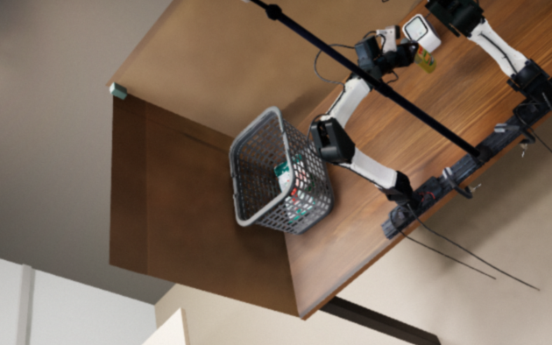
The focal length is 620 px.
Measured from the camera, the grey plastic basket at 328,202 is 2.23 metres away.
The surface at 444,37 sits 2.20 metres from the camera.
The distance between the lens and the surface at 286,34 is 2.34 metres.
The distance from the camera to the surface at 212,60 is 2.35 metres.
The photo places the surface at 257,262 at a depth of 2.24 metres.
